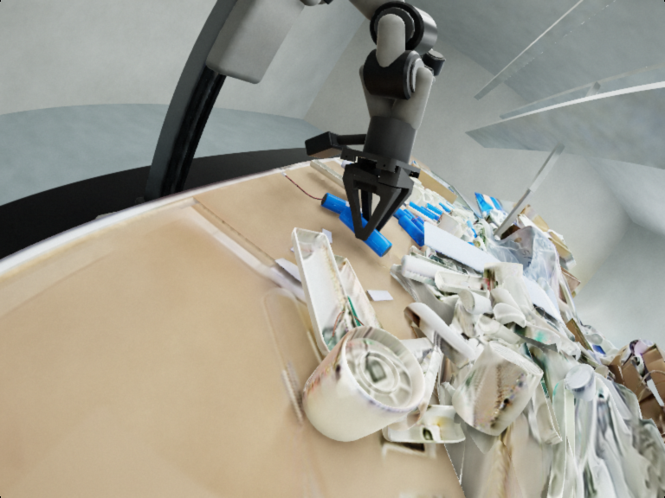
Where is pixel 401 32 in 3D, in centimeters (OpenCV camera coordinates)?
(6.9, -21.7, 22.3)

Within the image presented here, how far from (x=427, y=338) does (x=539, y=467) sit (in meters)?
0.161

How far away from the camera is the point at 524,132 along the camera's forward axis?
1527 mm

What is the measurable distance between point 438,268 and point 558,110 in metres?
1.194

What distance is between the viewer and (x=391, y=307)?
294 mm

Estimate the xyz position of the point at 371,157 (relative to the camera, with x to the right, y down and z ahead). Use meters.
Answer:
(0.039, -0.093, 0.280)

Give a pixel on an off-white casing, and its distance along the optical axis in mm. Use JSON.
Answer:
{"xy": [545, 408], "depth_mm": 134}

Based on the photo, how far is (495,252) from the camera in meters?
0.779

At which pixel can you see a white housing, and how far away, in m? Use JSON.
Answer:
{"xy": [347, 392], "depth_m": 0.125}

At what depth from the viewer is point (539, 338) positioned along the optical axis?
0.618ft

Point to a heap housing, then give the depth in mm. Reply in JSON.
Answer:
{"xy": [511, 374], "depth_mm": 145}

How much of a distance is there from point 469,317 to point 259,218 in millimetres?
246

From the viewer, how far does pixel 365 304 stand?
255 millimetres

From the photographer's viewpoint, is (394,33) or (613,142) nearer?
(394,33)

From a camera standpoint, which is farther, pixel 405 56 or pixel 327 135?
pixel 327 135

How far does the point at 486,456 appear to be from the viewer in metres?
0.141

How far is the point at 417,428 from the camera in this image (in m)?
0.169

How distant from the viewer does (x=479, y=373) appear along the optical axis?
0.537 feet

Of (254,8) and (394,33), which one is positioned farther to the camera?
(254,8)

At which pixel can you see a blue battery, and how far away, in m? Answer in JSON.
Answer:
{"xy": [380, 245], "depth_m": 0.334}

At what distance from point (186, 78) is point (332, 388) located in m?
0.901
